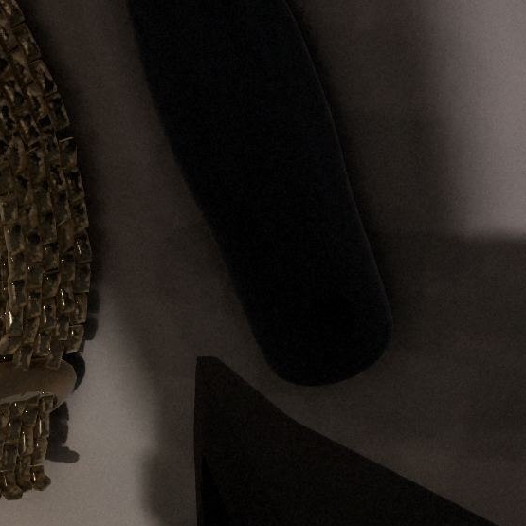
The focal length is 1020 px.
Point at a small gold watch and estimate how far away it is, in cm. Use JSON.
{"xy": [32, 370], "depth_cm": 20.1}
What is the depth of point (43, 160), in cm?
17.8
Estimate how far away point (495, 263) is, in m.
0.173
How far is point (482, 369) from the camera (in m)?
0.185
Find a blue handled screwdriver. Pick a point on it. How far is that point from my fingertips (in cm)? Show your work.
Where the fingertips would meet: at (84, 395), depth ≈ 14.2 cm
Blue handled screwdriver: at (320, 295), depth ≈ 16.0 cm
Forward = object depth - fingertip depth = 16.0 - 14.2 = 1.8 cm
Right of the fingertips ≈ 3.6 cm
Down from the fingertips ≈ -1.4 cm
Straight-line distance = √(forward² + right² + down²) = √(1.8² + 3.6² + (-1.4)²) = 4.3 cm
